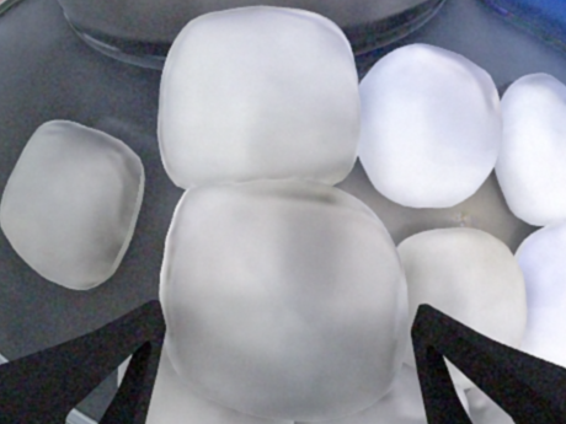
Operator: Estimate the distance from the camera to the wrapped rice packet at column 278, row 251. Tell me briefly.
Robot: Roughly 11.4 cm from the viewpoint.
Operator: Checking: how far is the spot at column 138, row 370 from my camera right now? Answer in a sentence.
Robot: The spot at column 138, row 370 sits about 9.3 cm away.
Operator: Is the spot at column 208, row 377 at less than 21 cm from the camera? (yes/no)
Robot: yes
Operator: How far does the spot at column 257, row 350 lie from the point of view of this shot? Tell me briefly.
Robot: Roughly 10.7 cm.
Operator: what's the real distance the spot at column 193, row 180 to the wrapped rice packet at column 278, row 251
Answer in a sentence.
Robot: I'd say 4.5 cm.
Operator: Determine whether the spot at column 538, row 419 is positioned farther from the camera than the spot at column 193, row 180. (yes/no)
Robot: no
Operator: Estimate how far from the lens the spot at column 281, row 306 is. Tell me briefly.
Robot: Somewhere near 10.9 cm.
